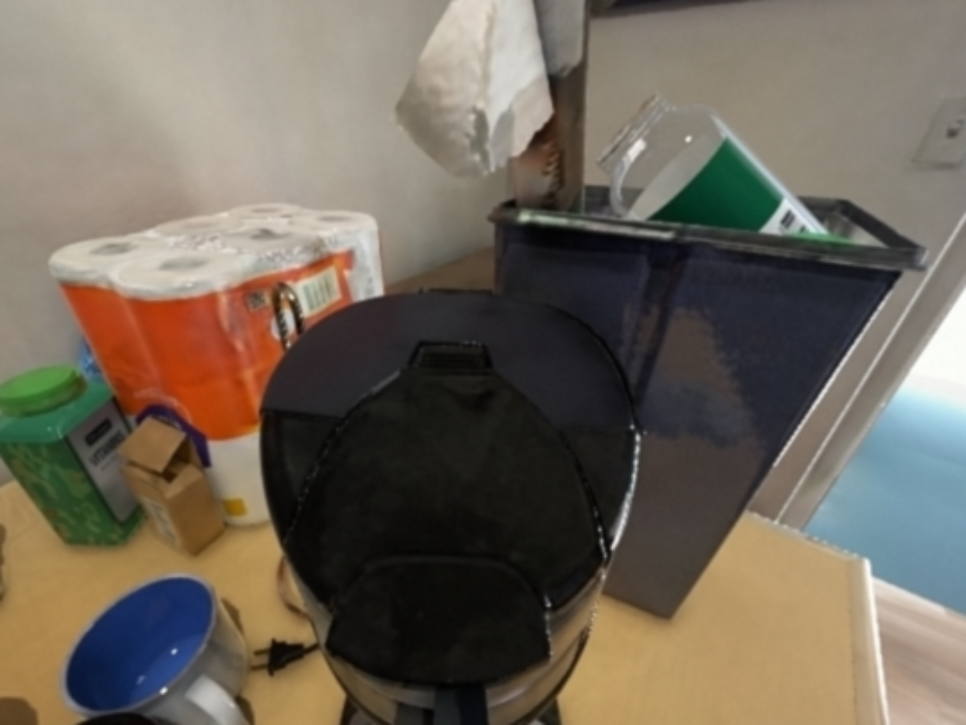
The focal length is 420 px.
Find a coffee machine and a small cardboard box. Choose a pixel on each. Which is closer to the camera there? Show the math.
Coffee machine: at (450, 502), depth ≈ 12.5 cm
Small cardboard box: at (152, 465), depth ≈ 41.1 cm
Comparison: 12.5 < 41.1
Answer: coffee machine
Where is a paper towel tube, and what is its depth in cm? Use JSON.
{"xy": [504, 44], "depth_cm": 17.8}
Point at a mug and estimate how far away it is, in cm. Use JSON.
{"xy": [157, 635], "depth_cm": 36.6}
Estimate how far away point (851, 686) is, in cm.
36.0
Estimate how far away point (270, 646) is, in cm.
37.3
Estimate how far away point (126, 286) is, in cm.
34.9
